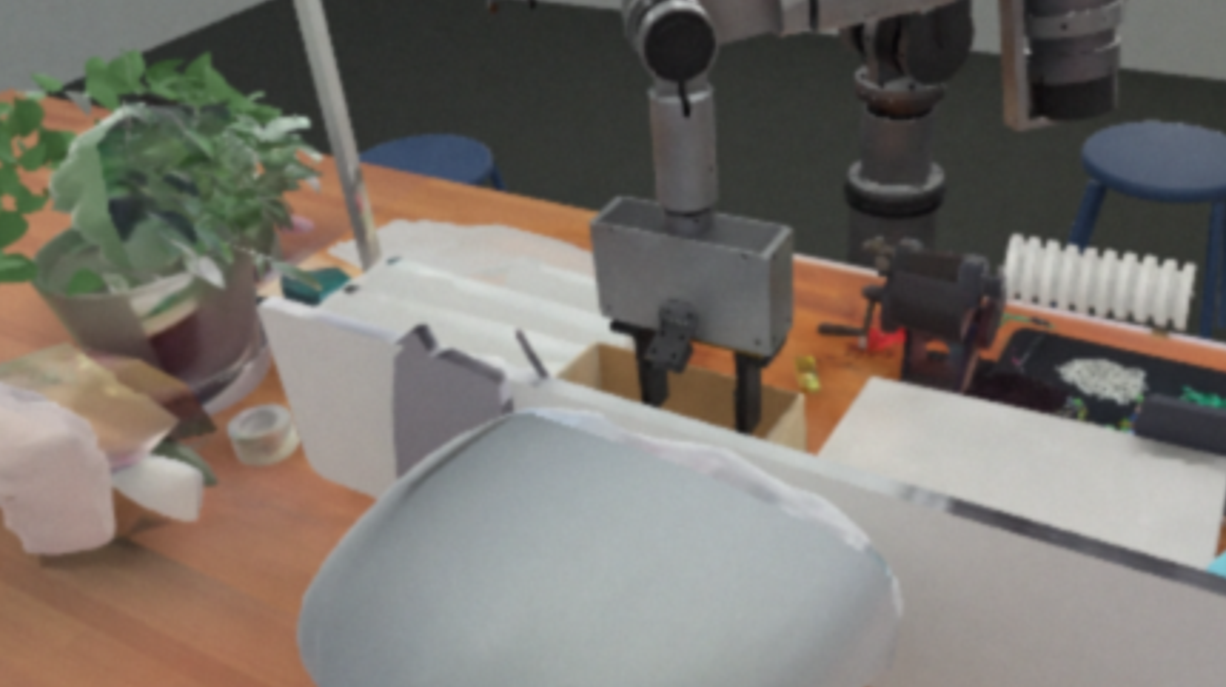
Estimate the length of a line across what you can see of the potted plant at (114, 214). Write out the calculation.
Real size ~ 31.9 cm
Endpoints: (71, 338), (169, 60)
Apparent size = sqrt((169 - 71)**2 + (338 - 60)**2) = 295 px
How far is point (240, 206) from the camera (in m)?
1.091
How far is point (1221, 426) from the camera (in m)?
0.870
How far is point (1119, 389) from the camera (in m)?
1.146
